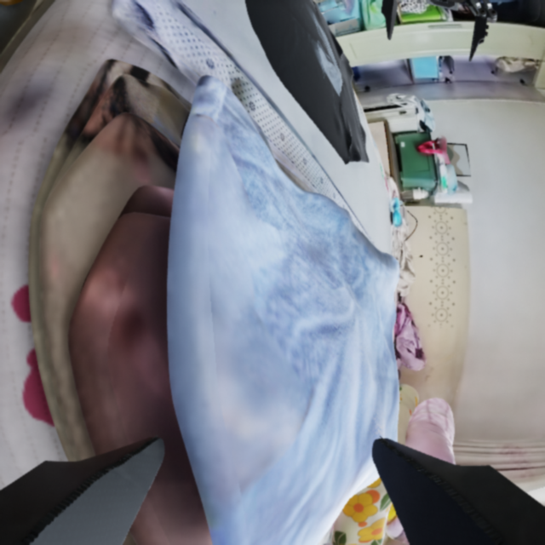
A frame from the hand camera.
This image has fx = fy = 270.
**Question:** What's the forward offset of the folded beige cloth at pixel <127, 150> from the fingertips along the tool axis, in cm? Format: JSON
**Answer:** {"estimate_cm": 2.1}

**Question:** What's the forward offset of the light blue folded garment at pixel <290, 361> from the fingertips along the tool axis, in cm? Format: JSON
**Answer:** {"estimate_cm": 3.5}

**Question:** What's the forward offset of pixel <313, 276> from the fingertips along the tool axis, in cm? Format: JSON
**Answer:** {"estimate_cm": 8.7}

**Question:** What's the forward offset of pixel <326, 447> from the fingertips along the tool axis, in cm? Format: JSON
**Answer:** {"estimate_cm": 3.9}

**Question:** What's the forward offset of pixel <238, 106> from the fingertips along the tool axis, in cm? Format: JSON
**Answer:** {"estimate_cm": 6.0}

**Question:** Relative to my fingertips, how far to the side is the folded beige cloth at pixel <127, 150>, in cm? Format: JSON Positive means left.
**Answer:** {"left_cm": 6.0}

